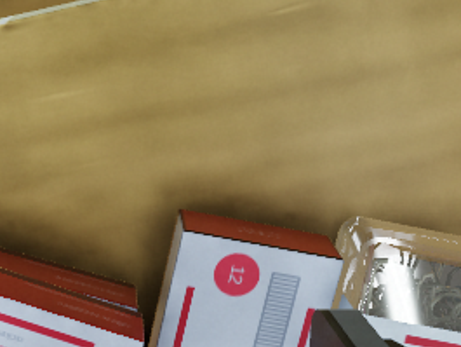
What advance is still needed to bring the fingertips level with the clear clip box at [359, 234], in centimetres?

approximately 5.3 cm

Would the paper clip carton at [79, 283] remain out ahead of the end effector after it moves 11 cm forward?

nope

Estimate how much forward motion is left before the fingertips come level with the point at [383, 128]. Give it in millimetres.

approximately 65 mm

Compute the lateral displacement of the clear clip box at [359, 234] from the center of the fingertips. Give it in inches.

2.6 in right

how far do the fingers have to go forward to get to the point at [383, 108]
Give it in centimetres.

approximately 6.5 cm

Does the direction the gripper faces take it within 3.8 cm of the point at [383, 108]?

nope

